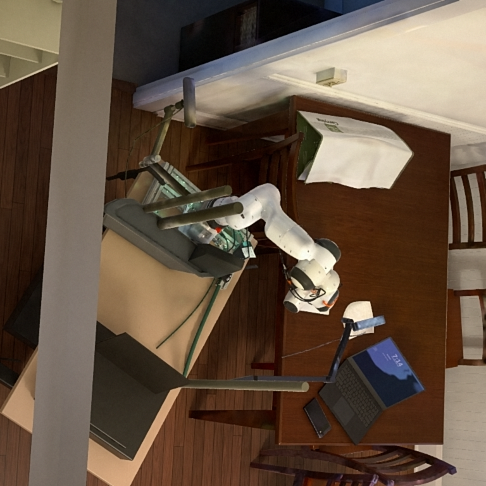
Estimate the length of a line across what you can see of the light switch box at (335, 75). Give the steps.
Actual size ≈ 13.3 cm
Edge pixels: (316, 81), (347, 72)
Apparent size = √((347 - 316)² + (81 - 72)²) = 32 px
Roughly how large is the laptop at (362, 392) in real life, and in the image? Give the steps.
Actual size ≈ 41.1 cm
Edge pixels: (332, 414), (407, 361)
Apparent size = √((407 - 332)² + (414 - 361)²) = 92 px
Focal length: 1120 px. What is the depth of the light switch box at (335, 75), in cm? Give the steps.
Depth = focal length · actual size / apparent size = 1120 · 13.3 / 32 = 465.5 cm
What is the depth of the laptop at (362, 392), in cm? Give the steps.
Depth = focal length · actual size / apparent size = 1120 · 41.1 / 92 = 500.3 cm
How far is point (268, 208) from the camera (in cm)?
425.1
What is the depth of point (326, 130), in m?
4.896
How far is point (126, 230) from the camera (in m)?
4.261
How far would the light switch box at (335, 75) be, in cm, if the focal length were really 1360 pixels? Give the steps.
Depth = focal length · actual size / apparent size = 1360 · 13.3 / 32 = 565.2 cm
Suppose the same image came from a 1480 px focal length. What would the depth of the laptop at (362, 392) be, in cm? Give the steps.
Depth = focal length · actual size / apparent size = 1480 · 41.1 / 92 = 661.2 cm
